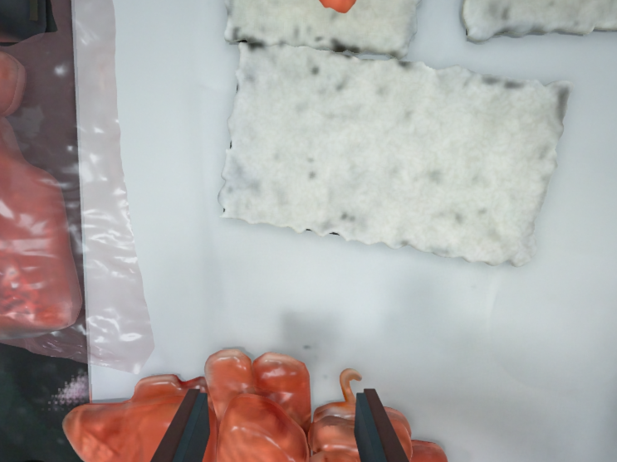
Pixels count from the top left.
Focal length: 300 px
* **lens-to-rice covered sheet @ (369, 179) distance:** 18.0 cm
* **camera depth of the spot at (302, 335):** 19.8 cm
* **depth at the salmon fillet @ (345, 408):** 19.5 cm
* **distance between the spot at (266, 456) and the rice covered sheet @ (369, 179):** 16.7 cm
* **the spot at (149, 78) depth estimate:** 17.8 cm
* **measured distance the salmon fillet @ (345, 408) to the spot at (265, 102):** 19.9 cm
* **the spot at (519, 320) range from camera:** 20.0 cm
